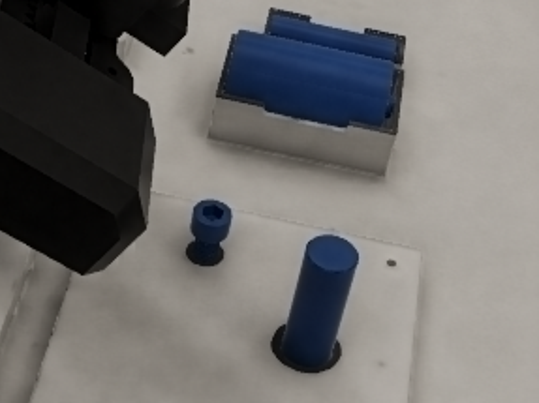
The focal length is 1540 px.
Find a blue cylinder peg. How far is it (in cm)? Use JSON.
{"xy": [308, 349], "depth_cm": 47.1}
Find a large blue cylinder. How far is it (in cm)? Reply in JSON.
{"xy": [258, 70], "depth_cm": 54.7}
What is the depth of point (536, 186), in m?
0.570
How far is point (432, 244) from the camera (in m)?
0.539
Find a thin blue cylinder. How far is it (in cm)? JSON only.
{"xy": [325, 38], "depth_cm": 59.3}
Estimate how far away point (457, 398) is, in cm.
48.8
